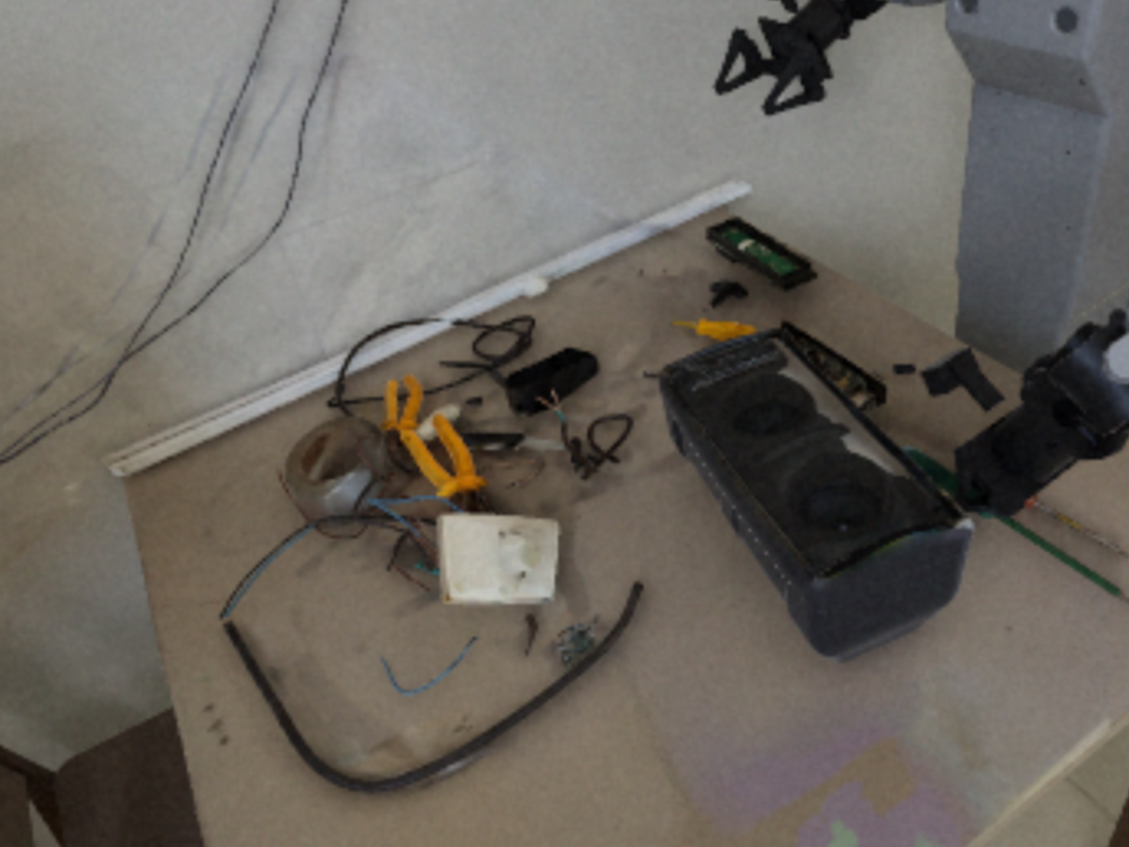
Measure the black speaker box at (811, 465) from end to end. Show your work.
True size: about 31.9 cm
Edge pixels: (726, 338), (918, 626)
Size in the image = sqrt((918 - 726)^2 + (626 - 338)^2) = 346 px
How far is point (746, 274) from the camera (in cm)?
122.2
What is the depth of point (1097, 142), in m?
0.98
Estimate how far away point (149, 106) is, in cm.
90.3
